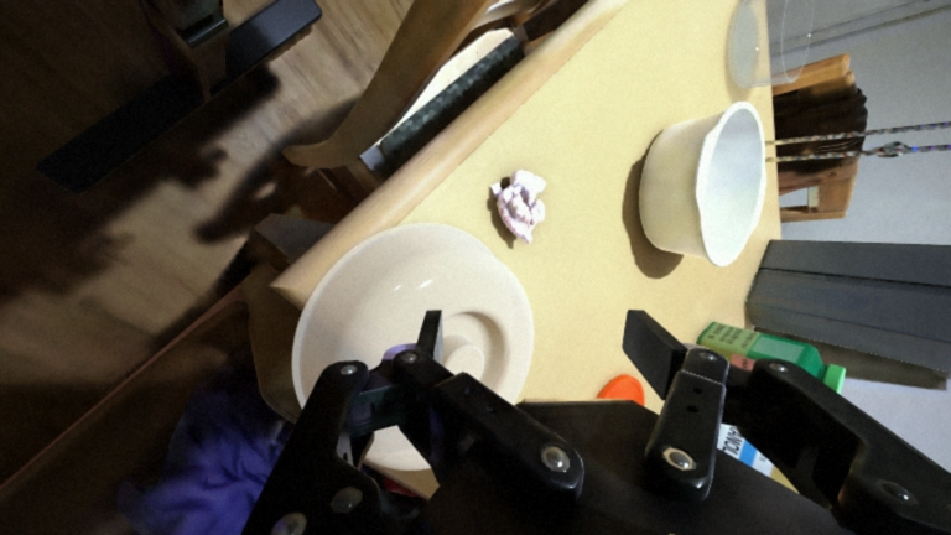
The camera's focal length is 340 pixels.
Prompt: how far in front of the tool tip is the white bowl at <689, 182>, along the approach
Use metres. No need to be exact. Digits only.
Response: 0.25

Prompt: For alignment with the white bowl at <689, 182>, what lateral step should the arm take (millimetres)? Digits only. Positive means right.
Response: +231

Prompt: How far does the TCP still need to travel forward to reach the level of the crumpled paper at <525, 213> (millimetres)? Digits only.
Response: 145

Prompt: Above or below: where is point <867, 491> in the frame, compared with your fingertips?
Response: Below.

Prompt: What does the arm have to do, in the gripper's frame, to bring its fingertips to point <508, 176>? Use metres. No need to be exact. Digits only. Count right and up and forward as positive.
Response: (+0.01, +0.06, +0.18)

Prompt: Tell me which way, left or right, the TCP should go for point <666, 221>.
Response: right

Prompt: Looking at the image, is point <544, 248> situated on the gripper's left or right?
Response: right

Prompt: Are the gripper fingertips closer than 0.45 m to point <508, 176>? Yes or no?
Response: Yes.

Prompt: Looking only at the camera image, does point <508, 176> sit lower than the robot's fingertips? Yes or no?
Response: No.

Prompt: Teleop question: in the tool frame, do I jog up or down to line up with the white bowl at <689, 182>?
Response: up

